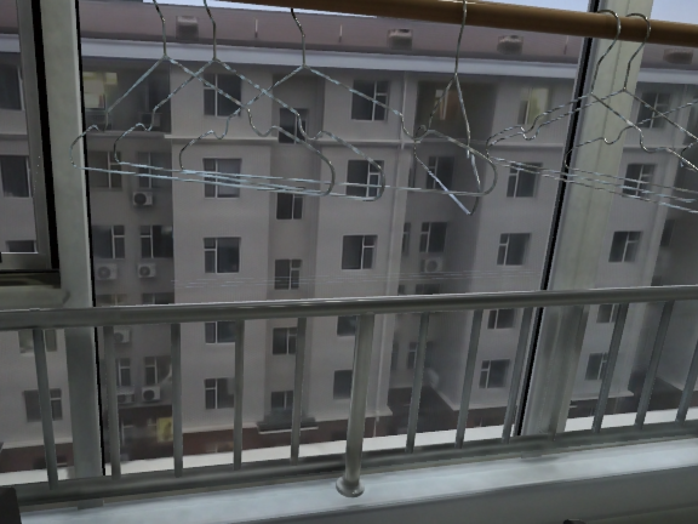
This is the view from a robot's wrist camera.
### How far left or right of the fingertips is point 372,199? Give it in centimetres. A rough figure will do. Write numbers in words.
six centimetres to the right

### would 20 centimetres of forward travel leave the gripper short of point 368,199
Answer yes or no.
yes

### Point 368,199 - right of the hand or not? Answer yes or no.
yes

